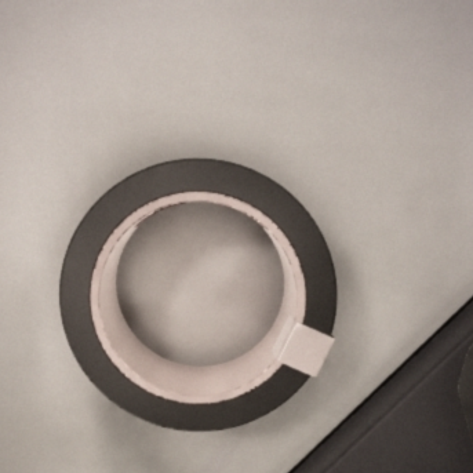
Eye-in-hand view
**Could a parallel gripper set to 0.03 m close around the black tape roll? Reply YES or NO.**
NO

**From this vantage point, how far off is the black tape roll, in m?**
0.112

